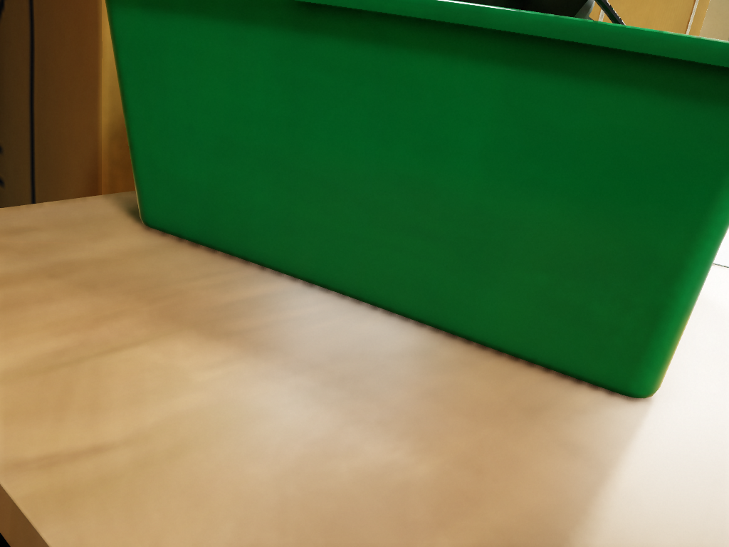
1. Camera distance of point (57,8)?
Approximately 51.5 centimeters.
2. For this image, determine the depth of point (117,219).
Approximately 42.3 centimeters.
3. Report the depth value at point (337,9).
Approximately 31.0 centimeters.
